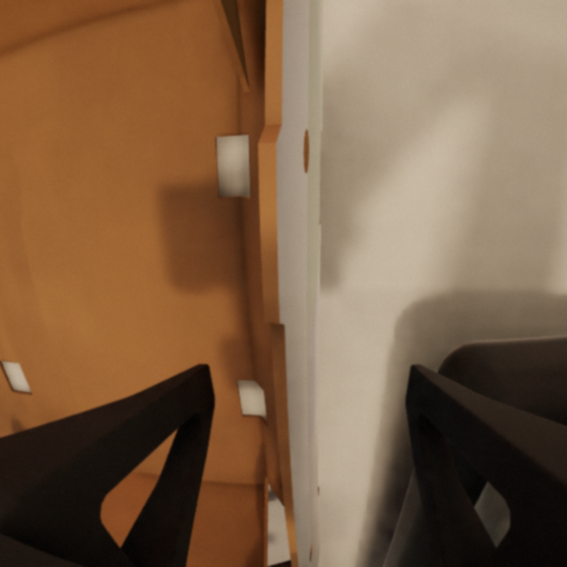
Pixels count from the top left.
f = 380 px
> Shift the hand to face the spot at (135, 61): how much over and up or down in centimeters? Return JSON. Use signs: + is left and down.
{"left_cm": 10.9, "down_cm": -12.2}
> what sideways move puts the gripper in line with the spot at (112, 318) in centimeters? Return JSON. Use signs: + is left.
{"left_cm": 15.0}
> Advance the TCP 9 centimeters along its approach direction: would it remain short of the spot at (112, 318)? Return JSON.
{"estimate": true}
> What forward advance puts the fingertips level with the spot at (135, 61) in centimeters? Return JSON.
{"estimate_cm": 13.6}
